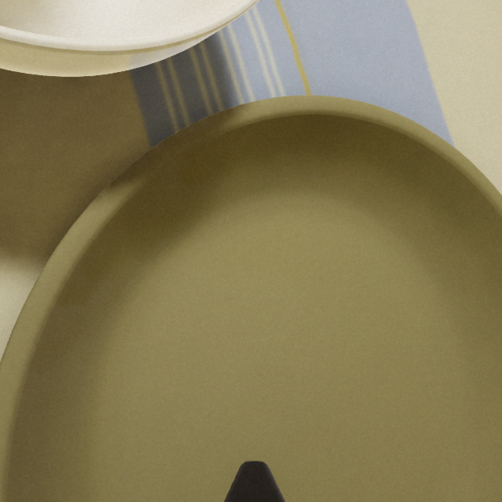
How far would the fingers have to move in a straight line to touch point (406, 376)? Answer: About 127 mm from point (406, 376).
What's the image-vertical offset of point (210, 29) from the gripper's line in the wrist camera? Answer: 86 mm up in the tool frame.
how far sideways is point (210, 29) from the tool tip Answer: Approximately 9 mm to the left.
